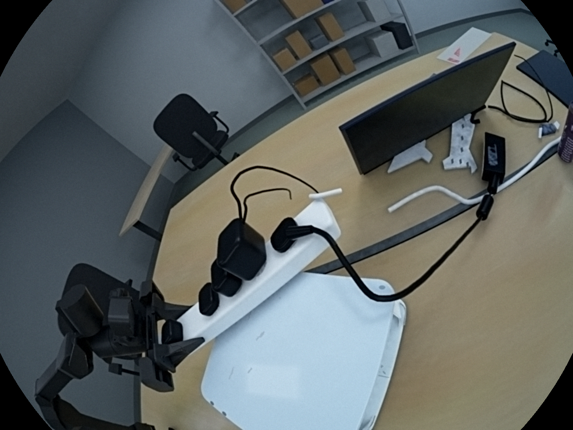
the angled black plug at (279, 239) camera range	257 millimetres.
distance between the flat black plug at (208, 295) and the angled black plug at (279, 239)	123 millimetres.
the large black charger at (236, 256) depth	232 millimetres.
range to the black screen at (450, 90)	249 millimetres.
camera range to the flat black plug at (208, 295)	265 millimetres.
